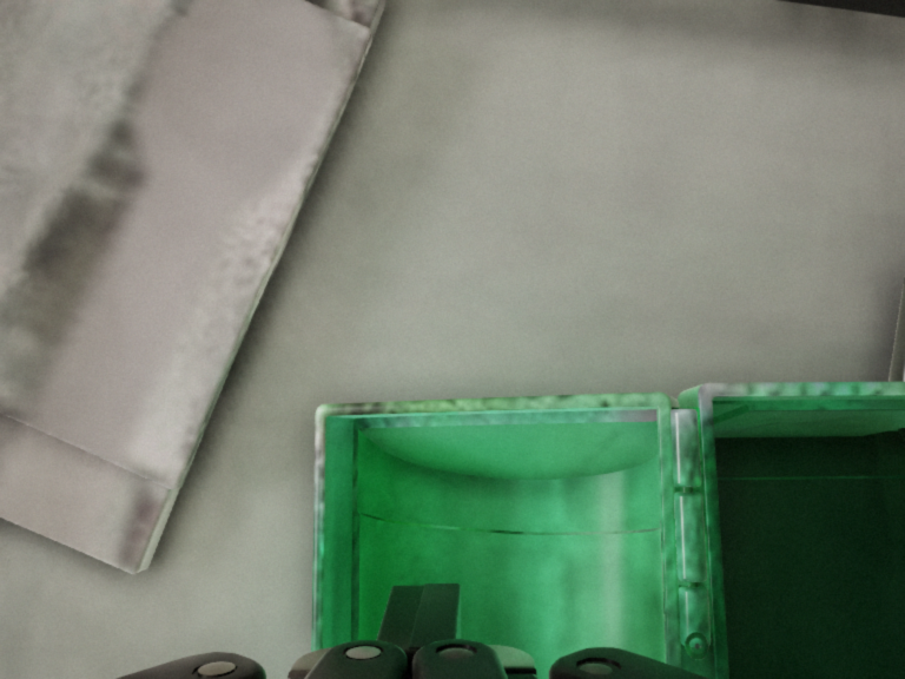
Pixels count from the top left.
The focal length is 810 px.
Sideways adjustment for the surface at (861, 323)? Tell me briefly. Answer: About 4.5 inches to the right.
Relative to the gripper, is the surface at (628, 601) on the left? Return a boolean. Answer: false
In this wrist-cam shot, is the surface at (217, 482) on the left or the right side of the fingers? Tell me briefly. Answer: Going by the photo, left.
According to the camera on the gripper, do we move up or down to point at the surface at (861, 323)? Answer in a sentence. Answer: The answer is up.
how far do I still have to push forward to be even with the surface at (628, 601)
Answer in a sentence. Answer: The surface at (628, 601) is 1.0 inches ahead.
